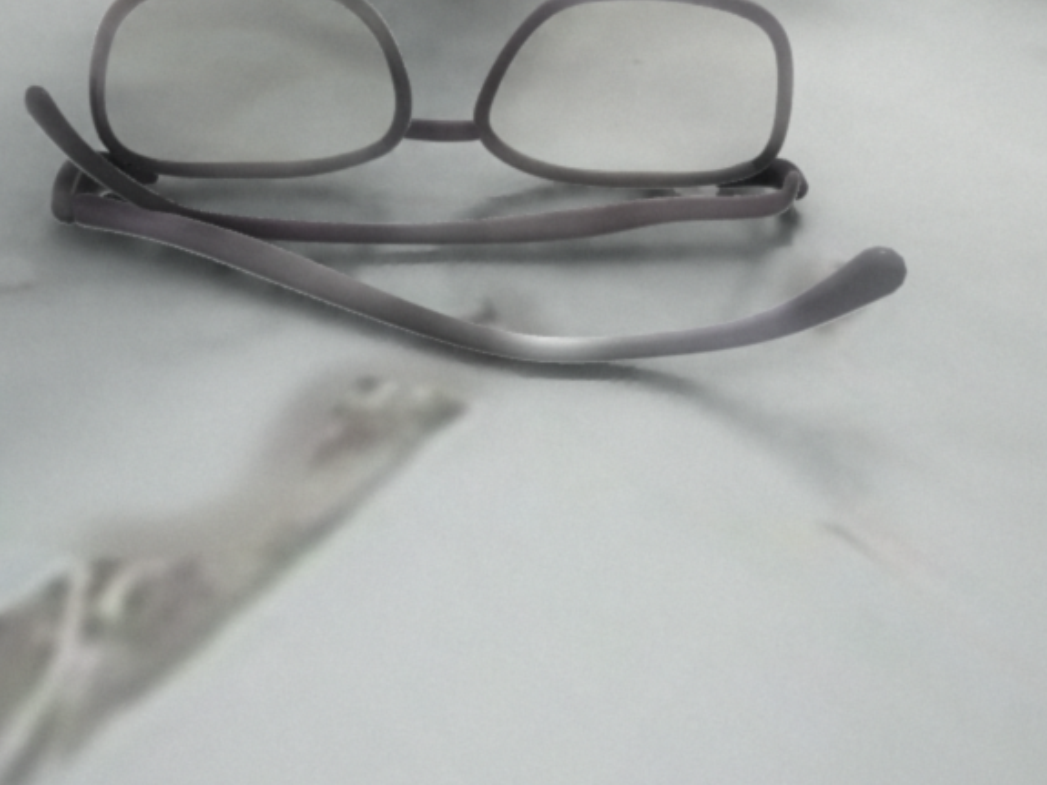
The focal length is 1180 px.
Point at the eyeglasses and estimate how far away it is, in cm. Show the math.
Location: (720, 93)
Opposite edges: (58, 147), (806, 181)
Span in pixels = sqrt((806 - 58)^2 + (181 - 147)^2) = 749 px
Actual span: about 14.5 cm
Distance from the camera = focal length * actual span / span in pixels = 1180 * 14.5 / 749 = 22.8 cm
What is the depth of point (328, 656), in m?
0.149
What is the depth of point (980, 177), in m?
0.262
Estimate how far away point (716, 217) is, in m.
0.231
